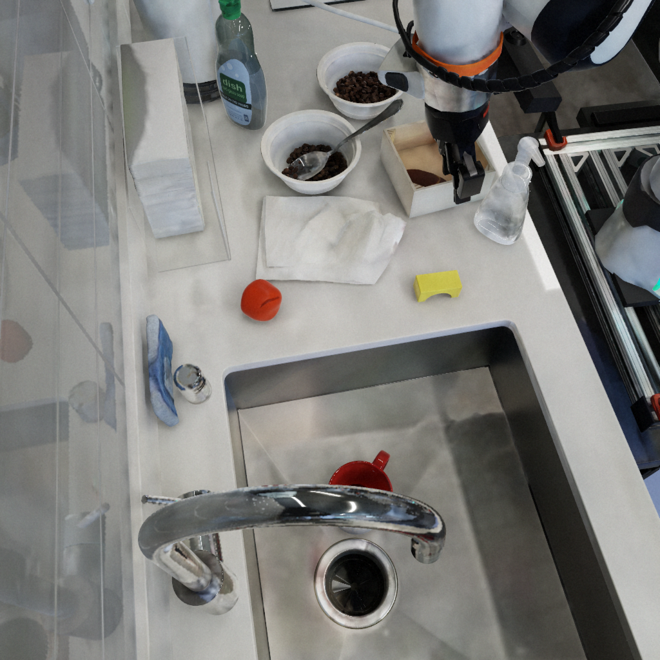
**Question:** For this image, determine the depth of the faucet at [313, 499].
A) 64.4 cm
B) 14.6 cm
C) 39.3 cm
D) 23.9 cm
**Answer:** C)

**Question:** In this picture, how far from the camera is point [309, 485]?
A) 40.3 cm
B) 80.0 cm
**Answer:** A)

**Question:** I want to know how far point [385, 446] is from the camera.
A) 98.5 cm
B) 69.4 cm
**Answer:** A)

